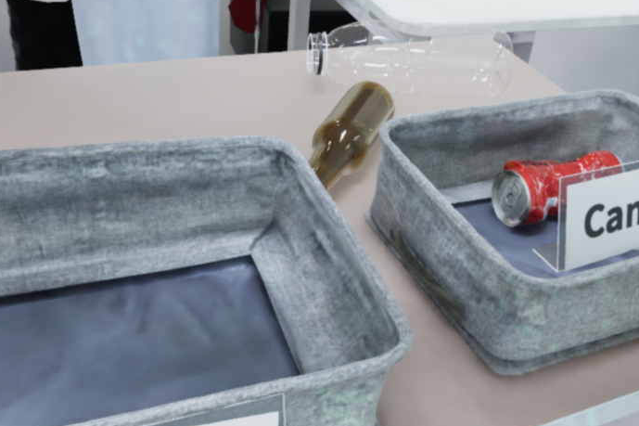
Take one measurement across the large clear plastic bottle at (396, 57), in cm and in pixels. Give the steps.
Physical span: about 22.4 cm
Endpoints: (307, 52), (512, 65)
Apparent span = sqrt((512 - 307)^2 + (65 - 52)^2) = 205 px
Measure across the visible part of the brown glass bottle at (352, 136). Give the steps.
Physical span: about 5.2 cm
Endpoints: (327, 116), (371, 152)
Apparent span = sqrt((371 - 327)^2 + (152 - 116)^2) = 57 px
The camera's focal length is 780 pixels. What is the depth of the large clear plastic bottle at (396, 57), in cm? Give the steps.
Depth = focal length * physical span / apparent span = 780 * 22.4 / 205 = 85.2 cm
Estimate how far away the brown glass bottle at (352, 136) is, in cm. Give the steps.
Depth = focal length * physical span / apparent span = 780 * 5.2 / 57 = 71.2 cm
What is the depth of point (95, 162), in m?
0.512
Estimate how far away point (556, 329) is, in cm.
54.8
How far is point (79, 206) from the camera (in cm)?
53.4
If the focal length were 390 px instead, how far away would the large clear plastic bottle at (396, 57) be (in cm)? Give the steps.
Depth = focal length * physical span / apparent span = 390 * 22.4 / 205 = 42.6 cm
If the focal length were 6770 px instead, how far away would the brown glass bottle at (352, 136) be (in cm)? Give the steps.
Depth = focal length * physical span / apparent span = 6770 * 5.2 / 57 = 617.6 cm
